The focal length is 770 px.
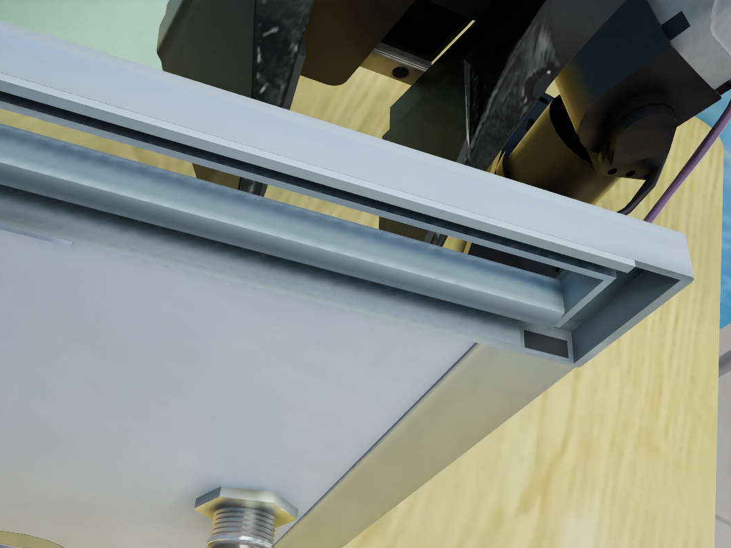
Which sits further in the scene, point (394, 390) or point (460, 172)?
point (394, 390)

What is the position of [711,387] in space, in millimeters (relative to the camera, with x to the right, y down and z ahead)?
(222, 73, 491)

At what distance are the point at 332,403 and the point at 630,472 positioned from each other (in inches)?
13.26

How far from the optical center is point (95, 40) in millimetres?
457

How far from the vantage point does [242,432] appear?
0.159m

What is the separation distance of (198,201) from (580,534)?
355mm

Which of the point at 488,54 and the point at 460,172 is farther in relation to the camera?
the point at 488,54

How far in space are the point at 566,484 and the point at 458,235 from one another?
1.139ft

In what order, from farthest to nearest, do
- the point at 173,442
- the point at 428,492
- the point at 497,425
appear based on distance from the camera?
the point at 428,492 → the point at 173,442 → the point at 497,425

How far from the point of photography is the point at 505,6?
21.6cm

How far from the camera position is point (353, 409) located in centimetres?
14.6

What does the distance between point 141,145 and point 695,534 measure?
0.425 m

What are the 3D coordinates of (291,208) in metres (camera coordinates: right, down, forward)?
(-0.010, -0.009, 0.106)

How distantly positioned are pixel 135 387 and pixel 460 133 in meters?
0.117

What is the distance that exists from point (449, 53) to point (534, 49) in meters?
0.037

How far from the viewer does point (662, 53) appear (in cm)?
36.3

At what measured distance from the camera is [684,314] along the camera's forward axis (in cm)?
52.0

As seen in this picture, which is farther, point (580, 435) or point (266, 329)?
point (580, 435)

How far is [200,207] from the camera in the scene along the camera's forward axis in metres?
0.100

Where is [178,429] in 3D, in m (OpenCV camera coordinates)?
(-0.039, 0.032, 0.160)

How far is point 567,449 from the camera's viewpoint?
1.390ft

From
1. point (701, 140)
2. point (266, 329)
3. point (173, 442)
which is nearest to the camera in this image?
point (266, 329)

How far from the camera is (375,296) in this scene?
0.380ft
